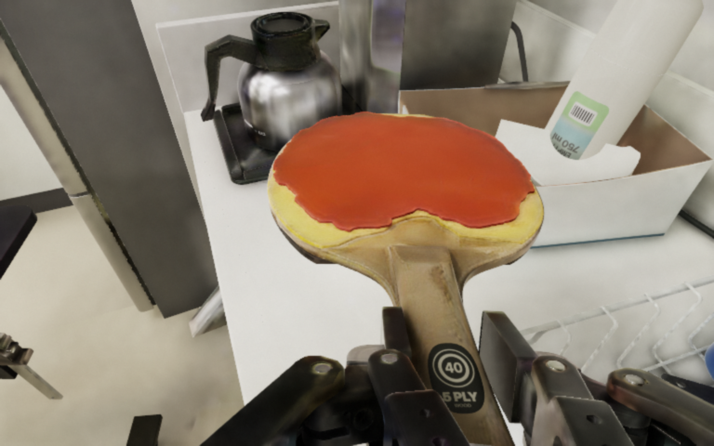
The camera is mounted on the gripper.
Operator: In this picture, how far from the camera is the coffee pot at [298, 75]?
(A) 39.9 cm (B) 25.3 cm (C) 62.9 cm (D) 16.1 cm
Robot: C
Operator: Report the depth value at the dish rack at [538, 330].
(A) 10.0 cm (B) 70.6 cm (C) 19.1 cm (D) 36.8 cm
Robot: D
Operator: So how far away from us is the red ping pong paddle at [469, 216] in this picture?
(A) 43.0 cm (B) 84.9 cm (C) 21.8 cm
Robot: C
